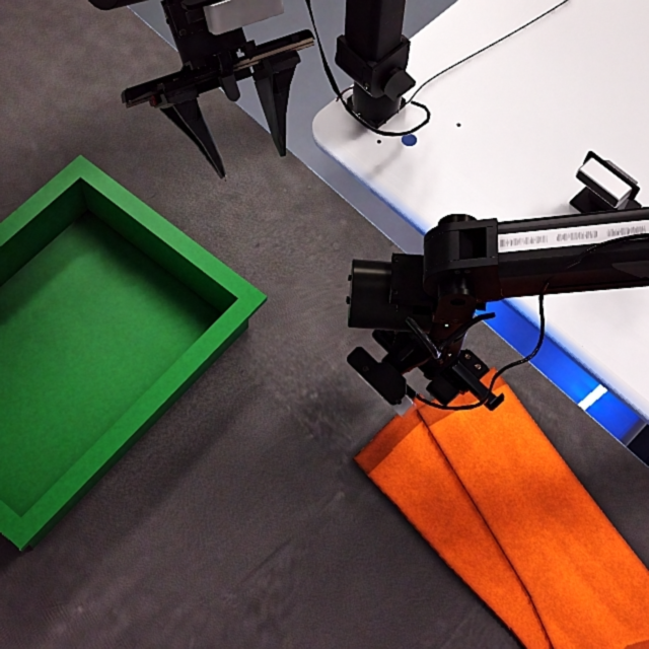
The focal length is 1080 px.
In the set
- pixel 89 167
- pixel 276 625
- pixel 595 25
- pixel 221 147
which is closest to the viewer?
pixel 276 625

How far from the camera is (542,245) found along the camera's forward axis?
86.4cm

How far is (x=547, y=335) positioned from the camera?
1.24 m

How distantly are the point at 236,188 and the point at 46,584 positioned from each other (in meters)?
0.51

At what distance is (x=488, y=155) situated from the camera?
134.2 centimetres

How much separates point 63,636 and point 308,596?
24.4 centimetres

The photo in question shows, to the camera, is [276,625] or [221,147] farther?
[221,147]

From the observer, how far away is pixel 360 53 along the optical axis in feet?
4.00

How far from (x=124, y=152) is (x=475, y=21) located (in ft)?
1.63

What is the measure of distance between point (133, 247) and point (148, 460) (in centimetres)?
26.0

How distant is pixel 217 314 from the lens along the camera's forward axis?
122.3cm

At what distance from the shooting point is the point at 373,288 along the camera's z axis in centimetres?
94.0

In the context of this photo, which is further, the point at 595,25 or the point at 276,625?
the point at 595,25

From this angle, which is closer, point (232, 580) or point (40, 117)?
point (232, 580)

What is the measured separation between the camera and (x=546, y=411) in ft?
3.93

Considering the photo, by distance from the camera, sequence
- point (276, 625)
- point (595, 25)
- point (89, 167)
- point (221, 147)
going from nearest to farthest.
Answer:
1. point (276, 625)
2. point (89, 167)
3. point (221, 147)
4. point (595, 25)

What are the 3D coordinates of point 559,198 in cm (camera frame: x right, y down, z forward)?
(28.6, -15.4, 131.9)

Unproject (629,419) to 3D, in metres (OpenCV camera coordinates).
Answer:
(0.432, 0.134, 1.532)

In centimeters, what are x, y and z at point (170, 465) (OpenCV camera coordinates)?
(-16.3, 15.0, 114.6)

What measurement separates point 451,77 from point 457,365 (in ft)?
1.65

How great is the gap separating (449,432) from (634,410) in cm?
21.6

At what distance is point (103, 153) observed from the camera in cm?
131.7

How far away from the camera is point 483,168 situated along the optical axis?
1333 millimetres
